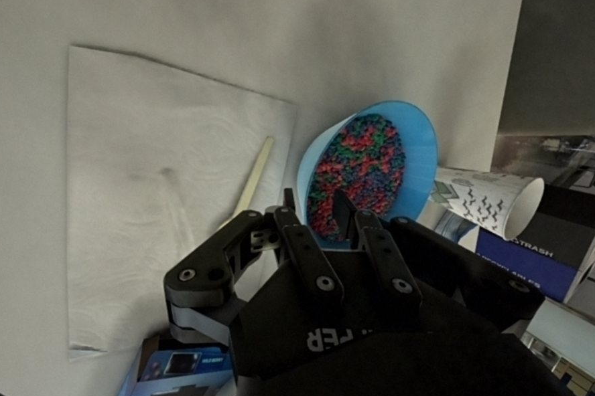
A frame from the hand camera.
Operator: What's the forward offset of the paper cup located at (508, 196) from the fingertips along the tool axis (meters)? Use a full sentence.
Robot: The gripper's remaining advance to be level with the paper cup located at (508, 196) is 0.073 m.
Operator: Is the blue bowl located at (410, 196) positioned less than 0.09 m from the arm's fingertips?
Robot: Nope.
Operator: Give me the in-plane correction for aiming the gripper at pixel (447, 144). In meters, please. Use a full sentence.
Robot: To aim the arm at pixel (447, 144), jog it 0.260 m to the right and 0.008 m up.
